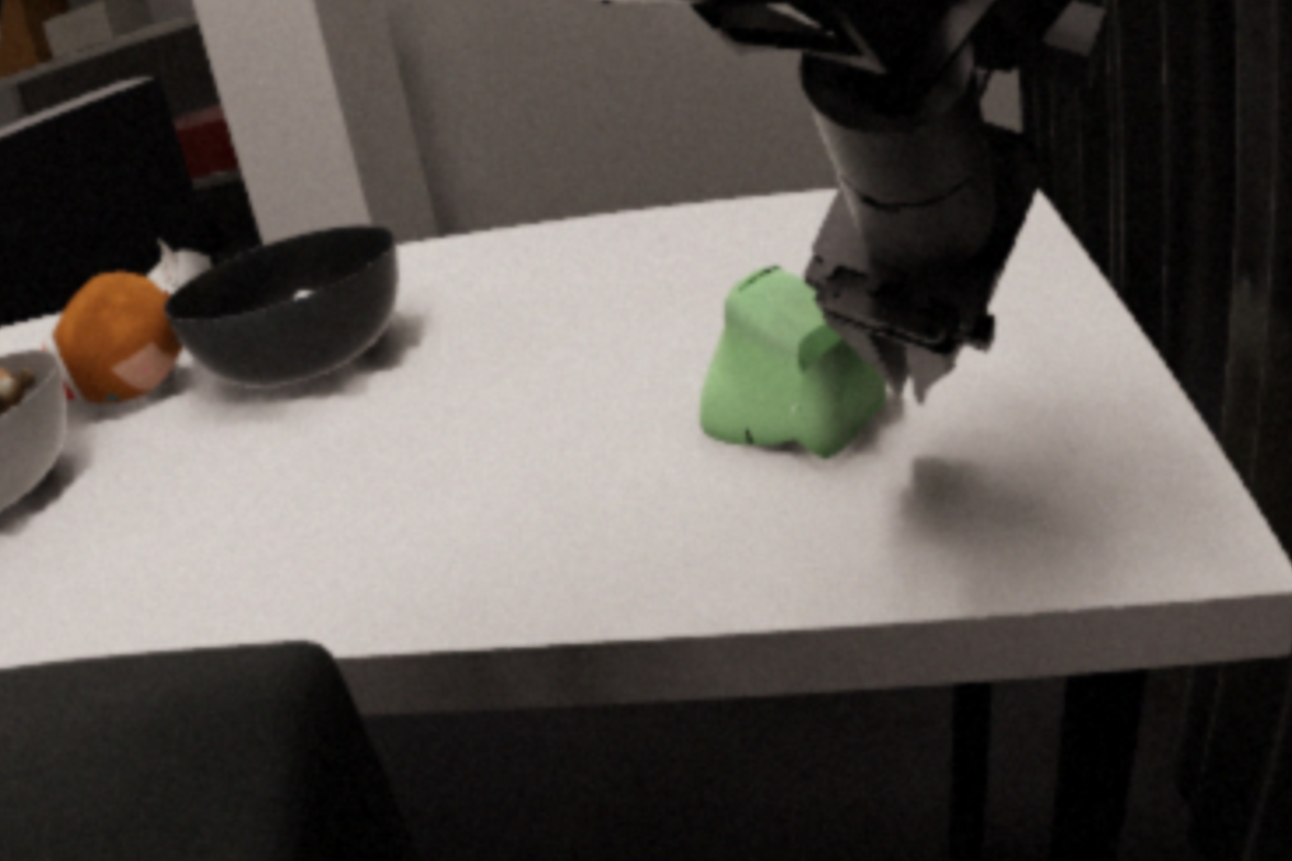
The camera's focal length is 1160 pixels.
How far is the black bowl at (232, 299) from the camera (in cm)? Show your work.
Actual size ≈ 15.3 cm
Opposite edges: (182, 346), (398, 274)
Apparent size = √((398 - 182)² + (346 - 274)²) = 228 px
Depth = focal length × actual size / apparent size = 1160 × 15.3 / 228 = 77.8 cm
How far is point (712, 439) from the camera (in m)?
0.590
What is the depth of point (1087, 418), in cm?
54.2
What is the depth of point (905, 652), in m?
0.449
